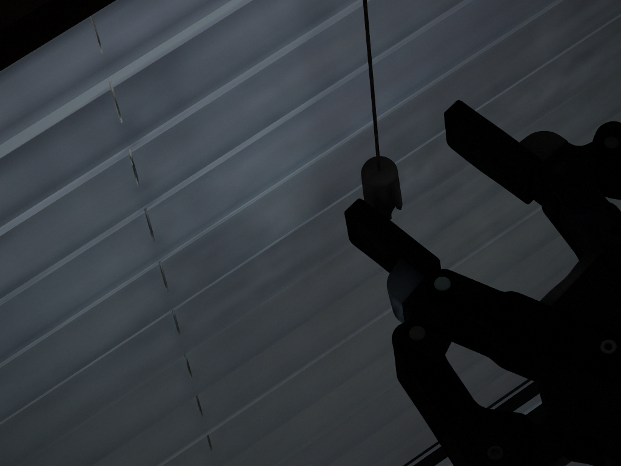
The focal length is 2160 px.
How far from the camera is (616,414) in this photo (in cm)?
65.6

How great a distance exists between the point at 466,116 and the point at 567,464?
0.443 meters

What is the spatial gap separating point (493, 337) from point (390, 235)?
0.047m

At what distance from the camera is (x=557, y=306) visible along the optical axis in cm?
67.6

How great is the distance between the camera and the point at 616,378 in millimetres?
662

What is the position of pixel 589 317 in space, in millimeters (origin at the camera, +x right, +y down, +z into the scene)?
(87, 26, 673)

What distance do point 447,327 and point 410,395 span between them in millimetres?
26

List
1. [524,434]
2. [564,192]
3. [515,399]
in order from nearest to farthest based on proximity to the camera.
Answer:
[524,434]
[564,192]
[515,399]

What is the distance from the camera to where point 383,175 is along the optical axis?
27.75 inches

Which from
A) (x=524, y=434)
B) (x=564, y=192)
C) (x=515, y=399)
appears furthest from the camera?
(x=515, y=399)

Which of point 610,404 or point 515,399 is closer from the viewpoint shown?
point 610,404

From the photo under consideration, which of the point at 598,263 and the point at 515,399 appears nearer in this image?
the point at 598,263

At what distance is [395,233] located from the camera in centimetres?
69.6

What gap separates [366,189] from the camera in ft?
2.325

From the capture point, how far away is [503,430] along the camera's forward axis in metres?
0.654

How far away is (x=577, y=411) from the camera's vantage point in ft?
2.156

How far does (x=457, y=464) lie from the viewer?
2.199ft

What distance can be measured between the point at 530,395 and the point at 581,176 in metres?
0.343

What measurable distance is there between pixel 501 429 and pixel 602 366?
3.7cm

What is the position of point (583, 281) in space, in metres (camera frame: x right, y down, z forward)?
(0.086, 0.015, 0.679)

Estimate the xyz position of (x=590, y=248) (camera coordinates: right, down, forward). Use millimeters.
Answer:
(90, 5, 694)
